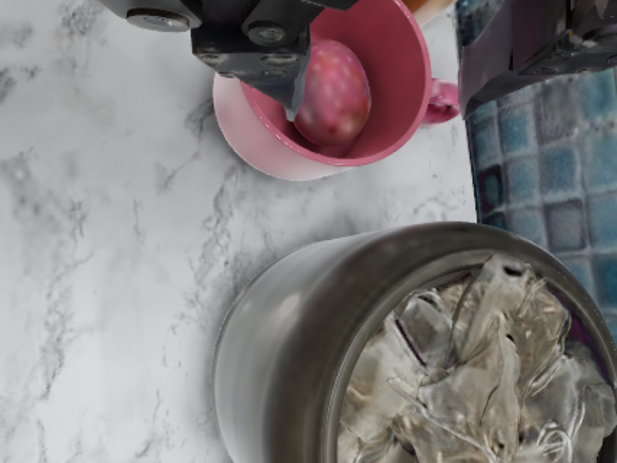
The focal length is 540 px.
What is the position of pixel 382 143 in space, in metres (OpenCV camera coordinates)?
(0.040, -0.048, 0.294)

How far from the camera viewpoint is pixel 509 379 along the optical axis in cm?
18.9

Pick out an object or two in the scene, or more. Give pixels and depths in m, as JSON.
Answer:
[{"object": "dark round pot", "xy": [291, 414], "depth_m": 0.186}]

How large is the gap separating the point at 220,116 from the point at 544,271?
18.8 cm

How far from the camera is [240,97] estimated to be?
25.7 cm

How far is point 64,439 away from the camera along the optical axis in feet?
0.938

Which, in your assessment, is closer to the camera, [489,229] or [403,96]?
[489,229]

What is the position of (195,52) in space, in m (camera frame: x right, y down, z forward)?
(-0.023, -0.037, 0.113)

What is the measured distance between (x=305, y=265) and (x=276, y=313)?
0.031 meters

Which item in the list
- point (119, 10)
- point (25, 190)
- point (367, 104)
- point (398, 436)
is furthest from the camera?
point (367, 104)

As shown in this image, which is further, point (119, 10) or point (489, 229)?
point (489, 229)

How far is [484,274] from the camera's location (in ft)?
0.669

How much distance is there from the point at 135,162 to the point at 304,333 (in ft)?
0.550

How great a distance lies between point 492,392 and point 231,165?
200mm

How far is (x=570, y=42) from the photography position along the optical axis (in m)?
0.116

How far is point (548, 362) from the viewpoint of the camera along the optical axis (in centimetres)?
21.5

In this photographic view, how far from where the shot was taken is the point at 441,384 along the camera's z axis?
19.7cm

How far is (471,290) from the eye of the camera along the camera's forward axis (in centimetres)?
20.2
